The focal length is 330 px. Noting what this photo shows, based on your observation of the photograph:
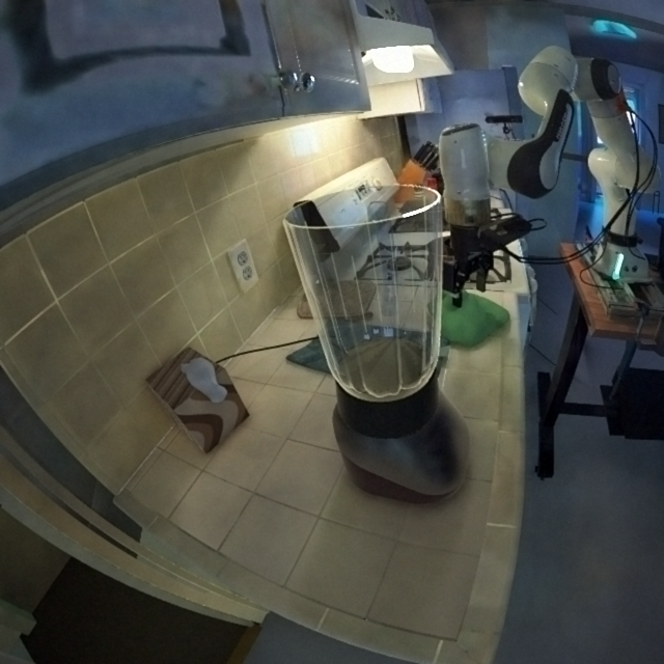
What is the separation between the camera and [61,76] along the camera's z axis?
0.374ft

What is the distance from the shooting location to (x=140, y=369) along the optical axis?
20.60 inches

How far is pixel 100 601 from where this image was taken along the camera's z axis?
3.017ft

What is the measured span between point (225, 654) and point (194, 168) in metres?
1.565

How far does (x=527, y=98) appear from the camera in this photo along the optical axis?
465 mm

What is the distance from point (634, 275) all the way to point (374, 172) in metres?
1.031

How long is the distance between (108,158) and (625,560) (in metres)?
1.745

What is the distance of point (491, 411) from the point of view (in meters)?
0.485

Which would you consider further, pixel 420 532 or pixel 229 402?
pixel 229 402

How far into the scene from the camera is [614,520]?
861 millimetres

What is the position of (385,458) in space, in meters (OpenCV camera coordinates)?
(0.061, 0.143, 0.354)

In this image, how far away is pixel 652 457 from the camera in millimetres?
988

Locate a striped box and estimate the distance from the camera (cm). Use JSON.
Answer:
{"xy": [180, 382], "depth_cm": 51.0}

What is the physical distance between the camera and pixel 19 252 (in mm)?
302

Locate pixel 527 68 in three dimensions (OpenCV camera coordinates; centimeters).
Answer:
(40.0, -53.8, 44.0)

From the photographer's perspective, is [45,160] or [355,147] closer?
[45,160]

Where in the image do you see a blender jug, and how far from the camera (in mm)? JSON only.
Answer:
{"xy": [355, 249], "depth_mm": 218}

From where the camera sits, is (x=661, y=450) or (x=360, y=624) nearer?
(x=360, y=624)

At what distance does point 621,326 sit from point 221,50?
1.014m
